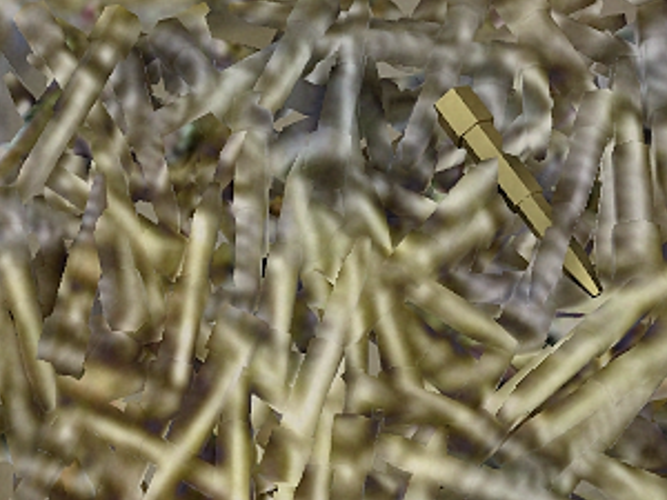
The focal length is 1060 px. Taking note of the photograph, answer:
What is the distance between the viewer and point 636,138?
0.140m

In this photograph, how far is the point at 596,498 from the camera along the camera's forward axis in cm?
12.9

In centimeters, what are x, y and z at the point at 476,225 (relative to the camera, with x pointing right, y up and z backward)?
(1.8, 0.3, -13.9)

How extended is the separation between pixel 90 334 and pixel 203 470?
0.99 inches

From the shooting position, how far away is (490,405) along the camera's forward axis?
0.127 meters

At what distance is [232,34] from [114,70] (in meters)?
0.022

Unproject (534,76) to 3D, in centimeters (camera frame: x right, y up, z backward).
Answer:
(2.6, 2.3, -14.5)

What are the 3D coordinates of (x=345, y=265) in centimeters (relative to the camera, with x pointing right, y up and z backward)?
(0.1, -0.2, -13.3)

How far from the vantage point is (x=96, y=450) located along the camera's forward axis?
0.130 meters

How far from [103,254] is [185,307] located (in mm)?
14

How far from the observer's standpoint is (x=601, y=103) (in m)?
0.143

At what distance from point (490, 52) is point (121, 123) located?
58 mm

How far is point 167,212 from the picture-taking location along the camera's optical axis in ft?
0.475

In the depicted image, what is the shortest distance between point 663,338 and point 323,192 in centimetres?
4.7

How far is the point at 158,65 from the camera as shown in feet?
0.544

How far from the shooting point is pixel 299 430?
0.124 m

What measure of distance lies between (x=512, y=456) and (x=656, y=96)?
0.053 meters

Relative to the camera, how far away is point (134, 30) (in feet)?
0.510
